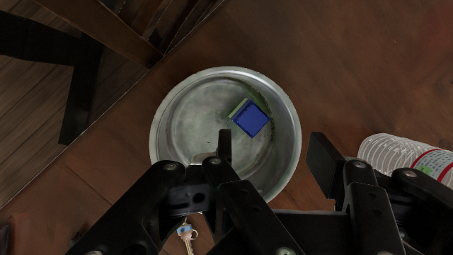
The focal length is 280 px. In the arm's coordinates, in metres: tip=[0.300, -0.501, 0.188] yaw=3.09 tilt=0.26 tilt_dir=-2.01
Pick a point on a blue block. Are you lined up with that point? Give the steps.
Blue block: at (251, 123)
Spot straight below the gripper: (227, 110)
Gap right in the image ≈ 0.022 m
Gap up in the image ≈ -0.010 m
Image right, in the arm's axes = (cos(yaw), sin(yaw)) = (cos(3.09), sin(3.09)) = (-0.999, 0.052)
Image up, in the arm's axes = (-sin(yaw), cos(yaw)) = (-0.052, -0.999)
Move = gap right × image right + gap up × image up = 0.022 × (-0.999, 0.052) + (-0.010) × (-0.052, -0.999) = (-0.021, 0.011) m
Goal = tip + move = (0.300, -0.501) + (-0.021, 0.011) = (0.279, -0.490) m
Length of the move = √((-0.021)² + 0.011²) = 0.024 m
Lined up (within 0.02 m)? 0.024 ≥ 0.02, so no
